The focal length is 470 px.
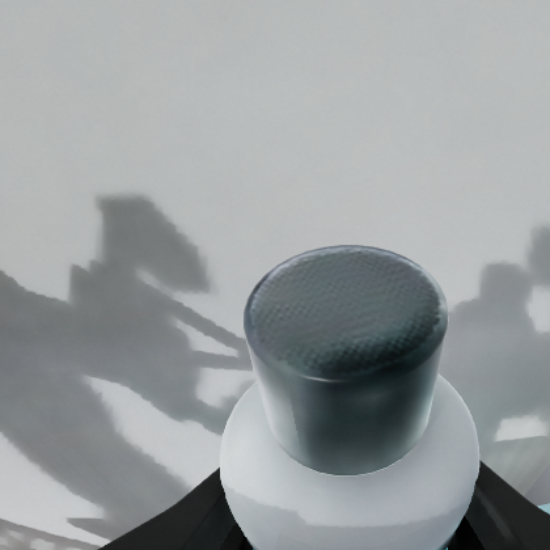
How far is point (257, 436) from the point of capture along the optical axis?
3.11 inches

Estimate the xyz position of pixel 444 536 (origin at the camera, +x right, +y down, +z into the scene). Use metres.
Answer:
(0.028, 0.045, 0.069)

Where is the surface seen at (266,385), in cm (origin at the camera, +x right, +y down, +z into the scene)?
(-0.1, 1.4, 6.0)

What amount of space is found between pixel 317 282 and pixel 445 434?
1.45 inches

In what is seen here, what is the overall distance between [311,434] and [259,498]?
2.2 cm

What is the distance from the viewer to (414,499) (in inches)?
2.64

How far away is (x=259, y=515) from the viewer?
2.83 inches

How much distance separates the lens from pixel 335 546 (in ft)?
0.21

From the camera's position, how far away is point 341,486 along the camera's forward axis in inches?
2.68

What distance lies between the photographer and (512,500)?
0.06 metres

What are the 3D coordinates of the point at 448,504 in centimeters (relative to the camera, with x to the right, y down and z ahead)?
(2.8, 3.8, 6.8)

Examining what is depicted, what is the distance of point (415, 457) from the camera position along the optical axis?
7.0 centimetres

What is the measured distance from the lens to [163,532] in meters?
0.06

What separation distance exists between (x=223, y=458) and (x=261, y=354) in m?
0.04

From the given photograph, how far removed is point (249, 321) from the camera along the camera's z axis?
60 mm

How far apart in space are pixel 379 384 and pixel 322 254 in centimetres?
2.4
